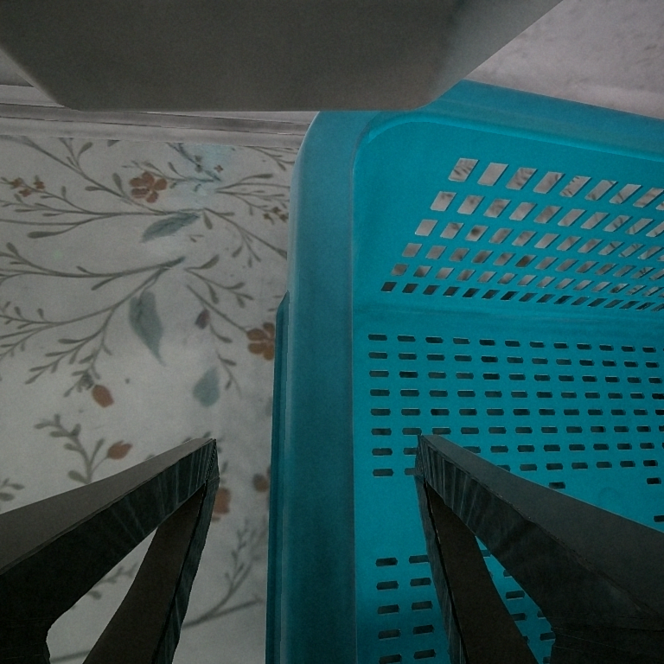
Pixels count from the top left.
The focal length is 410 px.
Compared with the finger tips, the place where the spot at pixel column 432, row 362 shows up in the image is higher.
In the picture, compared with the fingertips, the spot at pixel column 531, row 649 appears lower.
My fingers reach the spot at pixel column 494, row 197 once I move 5.9 cm to the right, 6.4 cm up and 5.8 cm forward.
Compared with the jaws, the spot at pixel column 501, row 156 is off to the right.
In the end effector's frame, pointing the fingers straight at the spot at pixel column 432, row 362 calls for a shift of 5.4 cm to the right and 1.4 cm down.
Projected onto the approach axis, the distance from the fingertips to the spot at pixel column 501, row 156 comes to 4.6 cm.
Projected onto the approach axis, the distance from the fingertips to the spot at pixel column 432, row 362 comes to 9.7 cm.
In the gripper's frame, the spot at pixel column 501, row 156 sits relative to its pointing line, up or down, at 7.6 cm up.
